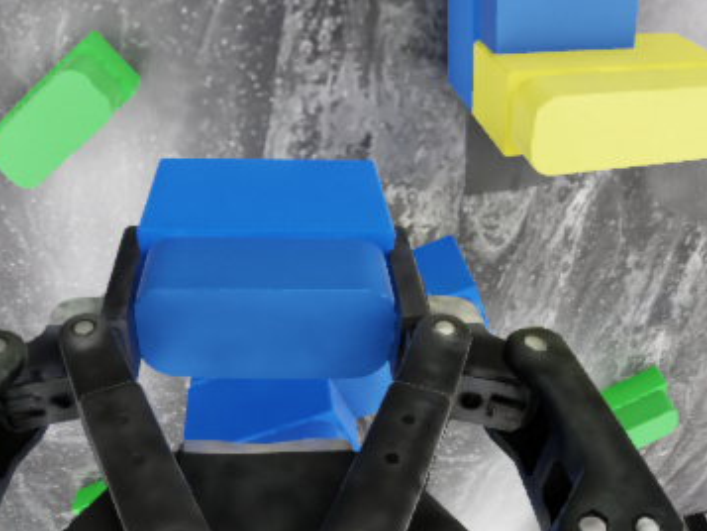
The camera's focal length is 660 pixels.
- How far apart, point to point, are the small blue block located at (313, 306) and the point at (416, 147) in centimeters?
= 17.8
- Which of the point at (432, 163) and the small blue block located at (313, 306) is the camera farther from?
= point at (432, 163)
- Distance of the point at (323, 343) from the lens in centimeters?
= 15.2
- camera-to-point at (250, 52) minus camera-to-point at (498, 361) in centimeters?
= 13.2
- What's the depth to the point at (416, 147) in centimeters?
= 30.7
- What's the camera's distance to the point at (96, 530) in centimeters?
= 9.6
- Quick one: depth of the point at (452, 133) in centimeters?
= 30.5
